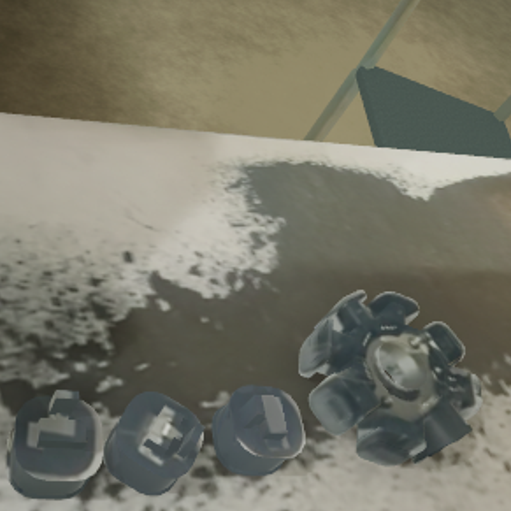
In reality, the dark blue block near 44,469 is 3.6 centimetres wide.
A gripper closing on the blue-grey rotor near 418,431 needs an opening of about 7.5 centimetres.
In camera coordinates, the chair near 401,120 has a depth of 100.5 centimetres.
